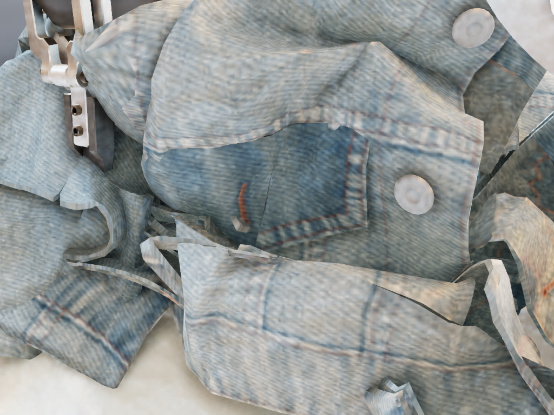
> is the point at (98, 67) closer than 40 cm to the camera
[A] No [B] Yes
B
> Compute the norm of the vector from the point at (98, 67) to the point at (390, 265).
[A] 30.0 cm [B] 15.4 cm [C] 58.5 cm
B
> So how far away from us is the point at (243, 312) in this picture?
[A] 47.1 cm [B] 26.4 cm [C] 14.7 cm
B
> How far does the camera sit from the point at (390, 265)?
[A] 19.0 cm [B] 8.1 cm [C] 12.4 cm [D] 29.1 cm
D
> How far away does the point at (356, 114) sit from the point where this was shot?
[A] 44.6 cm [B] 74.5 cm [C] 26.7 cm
C
